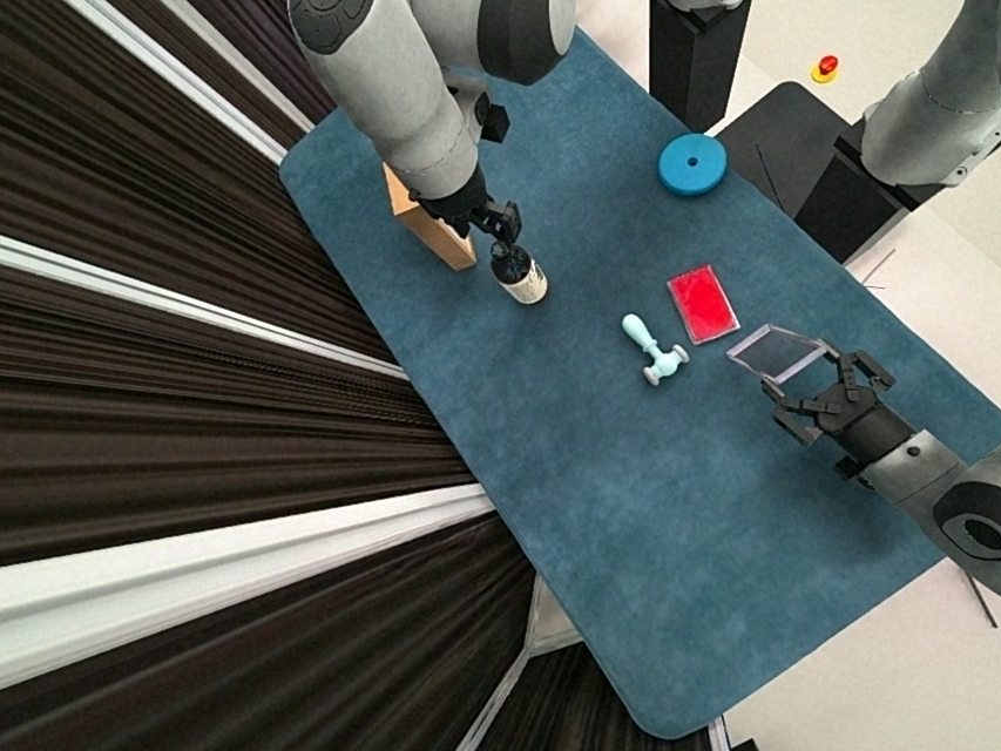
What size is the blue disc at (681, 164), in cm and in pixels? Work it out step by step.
Physical size ≈ 11.6 cm
Edge pixels: (658, 164), (726, 164)
Size in pixels = 726 - 658 = 68 px
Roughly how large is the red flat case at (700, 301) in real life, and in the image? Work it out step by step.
Physical size ≈ 12.1 cm
Edge pixels: (688, 273), (716, 336)
Size in pixels = √((716 - 688)² + (336 - 273)²) = 69 px
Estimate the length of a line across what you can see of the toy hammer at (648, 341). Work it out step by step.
Physical size ≈ 12.2 cm
Edge pixels: (628, 315), (672, 372)
Size in pixels = √((672 - 628)² + (372 - 315)²) = 72 px
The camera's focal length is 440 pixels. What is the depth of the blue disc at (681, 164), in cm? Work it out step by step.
Distance = focal length · physical size / size in pixels = 440 · 11.6 / 68 = 75.1 cm
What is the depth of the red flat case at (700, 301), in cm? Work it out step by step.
Distance = focal length · physical size / size in pixels = 440 · 12.1 / 69 = 77.2 cm
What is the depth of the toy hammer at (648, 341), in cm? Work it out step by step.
Distance = focal length · physical size / size in pixels = 440 · 12.2 / 72 = 74.6 cm
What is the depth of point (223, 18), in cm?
120.7
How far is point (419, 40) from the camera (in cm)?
32.4
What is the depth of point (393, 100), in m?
0.330
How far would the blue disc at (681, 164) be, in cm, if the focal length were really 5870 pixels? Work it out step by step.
Distance = focal length · physical size / size in pixels = 5870 · 11.6 / 68 = 1001.4 cm
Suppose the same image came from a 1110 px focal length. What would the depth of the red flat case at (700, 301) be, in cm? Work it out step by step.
Distance = focal length · physical size / size in pixels = 1110 · 12.1 / 69 = 194.7 cm
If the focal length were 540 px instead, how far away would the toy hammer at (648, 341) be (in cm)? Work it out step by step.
Distance = focal length · physical size / size in pixels = 540 · 12.2 / 72 = 91.5 cm
